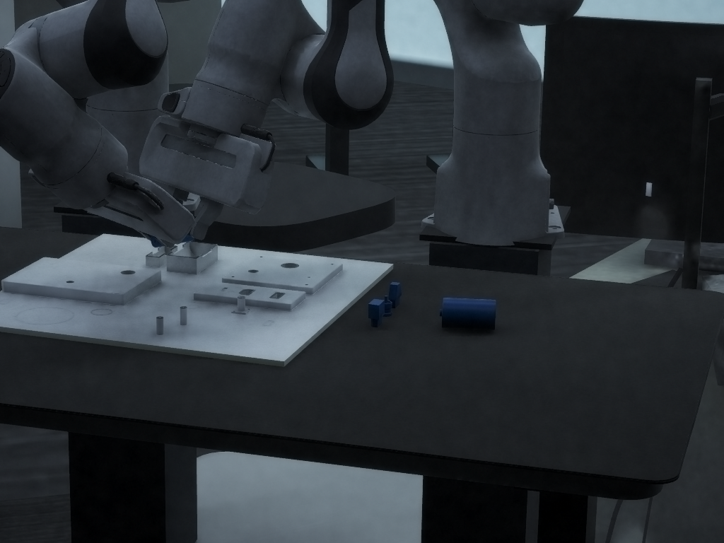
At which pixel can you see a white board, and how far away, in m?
[252,326], 1.974 m

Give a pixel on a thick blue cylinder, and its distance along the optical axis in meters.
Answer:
(461, 317), 1.980 meters

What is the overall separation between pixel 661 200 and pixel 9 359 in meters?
1.40

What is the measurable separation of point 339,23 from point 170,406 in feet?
1.61

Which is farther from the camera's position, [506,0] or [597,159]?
[597,159]

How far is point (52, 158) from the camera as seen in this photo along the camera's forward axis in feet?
6.22

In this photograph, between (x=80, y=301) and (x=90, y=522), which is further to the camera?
(x=90, y=522)

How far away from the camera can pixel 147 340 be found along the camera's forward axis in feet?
6.30

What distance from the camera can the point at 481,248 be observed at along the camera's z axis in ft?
7.64

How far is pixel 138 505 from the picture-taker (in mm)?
2540

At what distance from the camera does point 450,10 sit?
2.31m

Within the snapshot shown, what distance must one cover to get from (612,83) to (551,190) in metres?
0.21

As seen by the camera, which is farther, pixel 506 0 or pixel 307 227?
pixel 307 227

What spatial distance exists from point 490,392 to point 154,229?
407mm

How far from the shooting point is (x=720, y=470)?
9.470 ft

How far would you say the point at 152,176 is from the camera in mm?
2101

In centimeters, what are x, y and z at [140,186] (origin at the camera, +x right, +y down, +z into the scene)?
(-23.2, -8.9, 191.9)

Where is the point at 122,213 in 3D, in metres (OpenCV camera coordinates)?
(-0.257, -0.063, 1.971)

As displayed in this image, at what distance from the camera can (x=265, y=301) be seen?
2033mm
